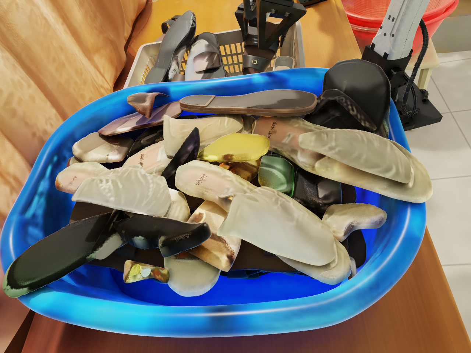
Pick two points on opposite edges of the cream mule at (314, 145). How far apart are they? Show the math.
Real size ≈ 26.1 cm
Edge pixels: (252, 126), (430, 180)
Size in pixels = √((430 - 252)² + (180 - 126)²) = 186 px
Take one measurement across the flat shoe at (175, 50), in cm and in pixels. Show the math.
Real size ≈ 7.1 cm
Edge pixels: (160, 44), (184, 54)
Size in pixels = √((184 - 160)² + (54 - 44)²) = 26 px
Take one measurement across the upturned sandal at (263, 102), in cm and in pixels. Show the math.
Real size ≈ 23.7 cm
Edge pixels: (179, 102), (317, 102)
Size in pixels = 317 - 179 = 138 px
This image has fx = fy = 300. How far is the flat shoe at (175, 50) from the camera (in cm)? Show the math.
Depth = focal length × real size / size in pixels = 300 × 7.1 / 26 = 81.9 cm
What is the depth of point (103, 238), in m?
0.420
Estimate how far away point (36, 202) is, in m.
0.502
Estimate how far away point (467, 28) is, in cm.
170.6
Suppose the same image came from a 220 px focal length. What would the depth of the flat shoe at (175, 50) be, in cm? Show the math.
Depth = focal length × real size / size in pixels = 220 × 7.1 / 26 = 60.1 cm
